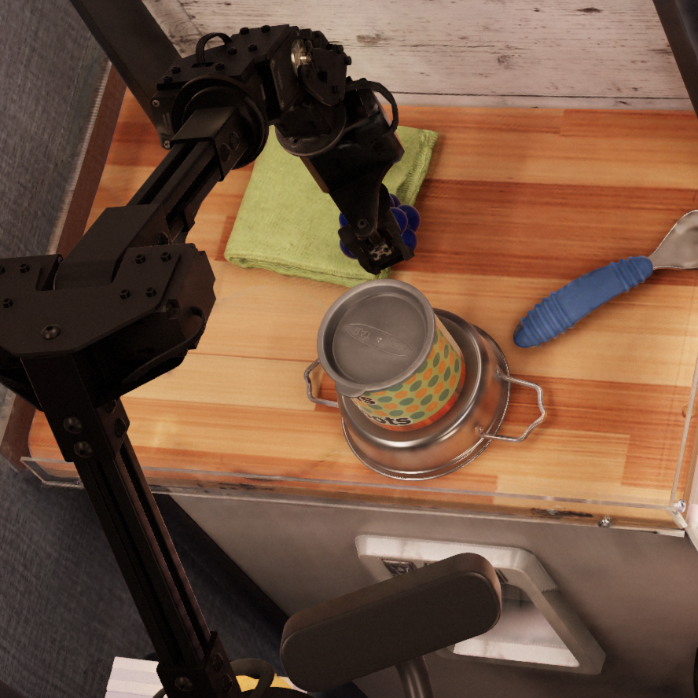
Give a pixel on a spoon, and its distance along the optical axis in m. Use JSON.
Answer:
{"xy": [578, 298], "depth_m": 1.602}

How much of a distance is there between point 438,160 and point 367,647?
0.58m

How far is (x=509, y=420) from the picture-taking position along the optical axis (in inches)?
63.12

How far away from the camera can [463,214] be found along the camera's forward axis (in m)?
1.67

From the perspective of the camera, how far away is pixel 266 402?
1659mm

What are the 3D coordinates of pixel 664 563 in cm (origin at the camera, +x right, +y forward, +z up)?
(17.6, 165.5, -12.0)

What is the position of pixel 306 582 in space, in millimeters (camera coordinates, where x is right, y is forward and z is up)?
(-26, 1831, -144)

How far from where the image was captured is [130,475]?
1.30 m

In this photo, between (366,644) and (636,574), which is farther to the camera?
(636,574)

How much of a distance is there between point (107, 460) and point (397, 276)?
0.42 m

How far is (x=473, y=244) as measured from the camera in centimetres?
165.9

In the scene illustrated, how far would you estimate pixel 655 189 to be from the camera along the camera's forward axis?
163.6 cm

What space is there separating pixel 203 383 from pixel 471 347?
0.17 m

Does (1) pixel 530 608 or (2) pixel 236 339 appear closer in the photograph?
(2) pixel 236 339

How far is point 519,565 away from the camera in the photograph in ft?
5.51

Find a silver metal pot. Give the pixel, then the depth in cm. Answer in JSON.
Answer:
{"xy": [398, 447], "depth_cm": 158.5}

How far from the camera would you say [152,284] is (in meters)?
1.26

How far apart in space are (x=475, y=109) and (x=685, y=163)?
0.13 m

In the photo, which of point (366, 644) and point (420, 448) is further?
point (420, 448)
